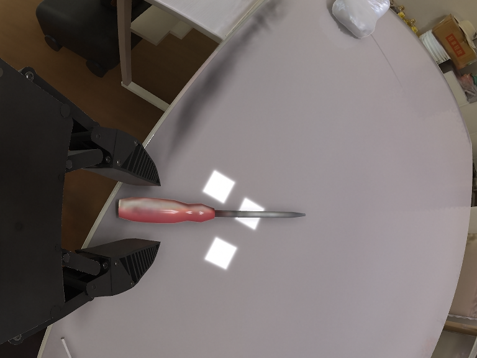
Relative to the jaws and in their own frame, pixel x=161, y=4 is 66 millimeters to the left, 325 millimeters up and 78 millimeters forward.
For alignment with pixel x=351, y=5, the direction of travel is right.
From the end effector fingertips to pixel x=356, y=30 it is 392 millimeters.
Looking down the gripper's axis, the fingertips are behind pixel x=351, y=5 by 99 millimeters.
To line the gripper up with pixel x=351, y=5 in its own frame, it must move 311 millimeters up.
